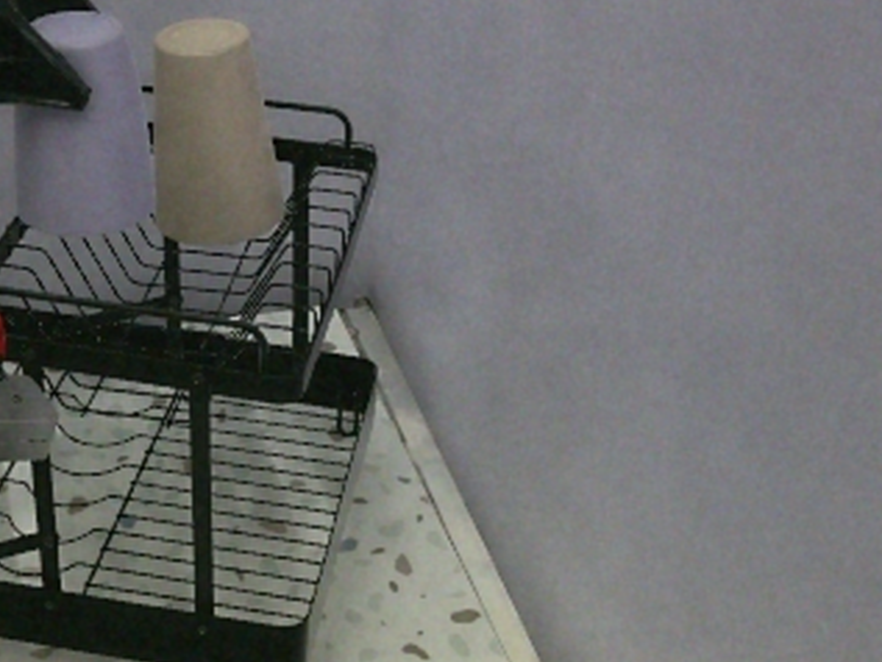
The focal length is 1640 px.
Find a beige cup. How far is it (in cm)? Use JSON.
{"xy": [207, 126], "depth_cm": 102.9}
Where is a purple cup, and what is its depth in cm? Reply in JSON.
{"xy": [68, 157], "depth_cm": 87.1}
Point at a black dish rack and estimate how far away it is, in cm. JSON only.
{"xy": [54, 337], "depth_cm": 124.9}
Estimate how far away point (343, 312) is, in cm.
141.8
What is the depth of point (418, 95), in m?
1.244
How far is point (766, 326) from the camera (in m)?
0.743
